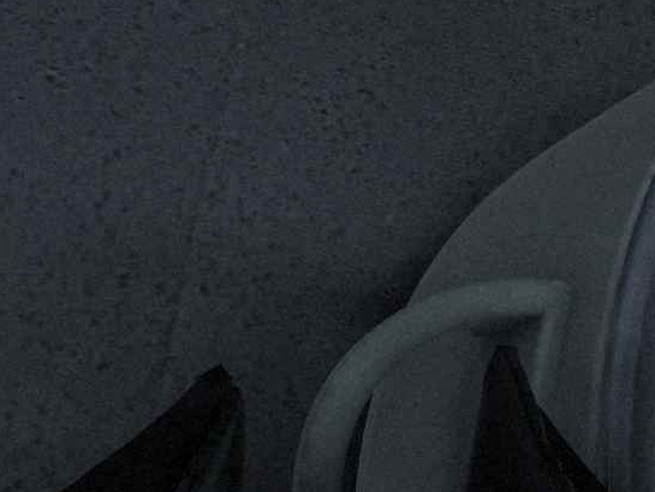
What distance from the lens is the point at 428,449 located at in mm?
171

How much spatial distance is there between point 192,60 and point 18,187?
0.064 m

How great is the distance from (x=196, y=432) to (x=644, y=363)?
7.4cm

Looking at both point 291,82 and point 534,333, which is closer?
point 534,333

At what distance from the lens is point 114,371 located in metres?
0.234

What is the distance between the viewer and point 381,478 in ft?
0.630

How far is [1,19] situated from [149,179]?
63mm

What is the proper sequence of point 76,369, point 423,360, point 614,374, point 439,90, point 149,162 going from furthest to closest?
1. point 439,90
2. point 149,162
3. point 76,369
4. point 423,360
5. point 614,374

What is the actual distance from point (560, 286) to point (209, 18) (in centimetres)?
17.1

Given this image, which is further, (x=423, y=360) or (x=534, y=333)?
(x=423, y=360)

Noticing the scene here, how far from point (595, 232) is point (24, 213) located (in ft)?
0.528

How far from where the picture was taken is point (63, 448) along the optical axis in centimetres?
22.6

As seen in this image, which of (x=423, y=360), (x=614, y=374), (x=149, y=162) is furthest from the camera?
(x=149, y=162)

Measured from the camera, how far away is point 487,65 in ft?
0.966

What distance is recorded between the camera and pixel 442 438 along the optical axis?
16.6 centimetres

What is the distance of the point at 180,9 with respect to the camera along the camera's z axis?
270mm

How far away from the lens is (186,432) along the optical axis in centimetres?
8.9

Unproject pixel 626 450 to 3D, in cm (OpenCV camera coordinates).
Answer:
(4.1, 2.8, 11.7)

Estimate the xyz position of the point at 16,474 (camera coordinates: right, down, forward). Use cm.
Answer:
(-7.8, 5.7, 22.1)

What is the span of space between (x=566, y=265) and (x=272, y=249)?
0.124 metres

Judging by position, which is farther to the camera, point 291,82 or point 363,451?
point 291,82

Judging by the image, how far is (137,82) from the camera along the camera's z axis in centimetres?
26.0

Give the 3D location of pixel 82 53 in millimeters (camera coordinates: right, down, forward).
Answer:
(-72, -56, 258)
